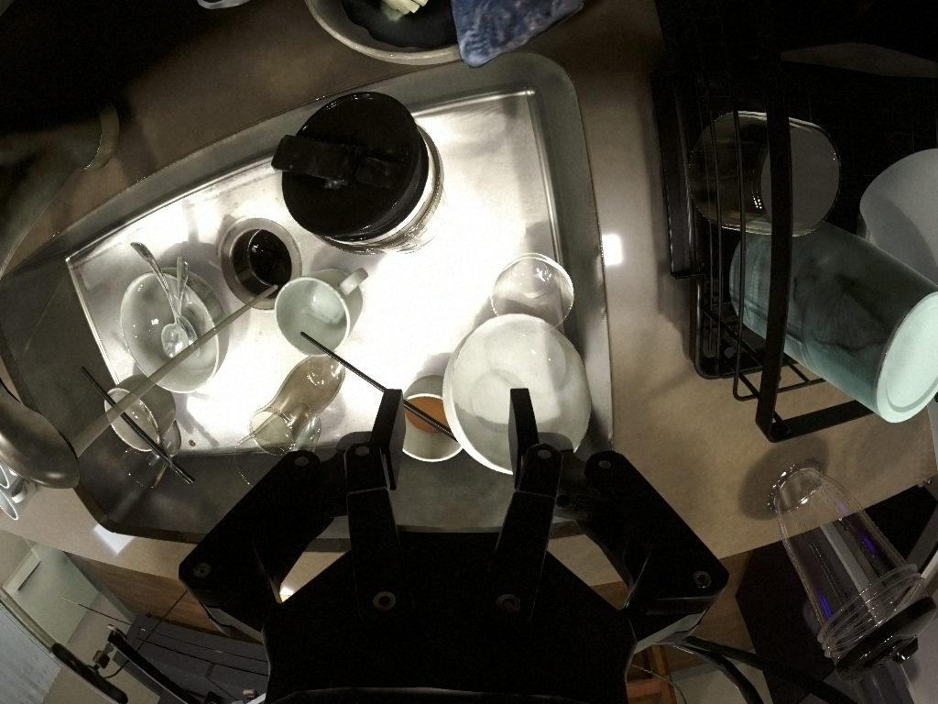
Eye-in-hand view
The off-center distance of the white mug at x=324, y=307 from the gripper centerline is 14 cm to the left.
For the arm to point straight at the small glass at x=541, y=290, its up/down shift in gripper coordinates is 5 cm down.
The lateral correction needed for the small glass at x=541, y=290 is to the right.
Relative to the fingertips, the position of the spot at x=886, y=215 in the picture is higher.
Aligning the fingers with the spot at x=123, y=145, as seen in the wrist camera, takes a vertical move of 14 cm up.
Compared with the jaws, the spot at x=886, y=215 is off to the right.
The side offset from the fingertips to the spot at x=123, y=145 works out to 27 cm to the left.
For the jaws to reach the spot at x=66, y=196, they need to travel 36 cm to the left, 11 cm up and 14 cm forward.
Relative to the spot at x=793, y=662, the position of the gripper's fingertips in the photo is higher.
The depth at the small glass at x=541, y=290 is 46 cm.
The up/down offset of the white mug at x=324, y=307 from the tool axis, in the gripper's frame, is 5 cm down.
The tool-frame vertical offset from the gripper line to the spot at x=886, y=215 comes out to 10 cm up.
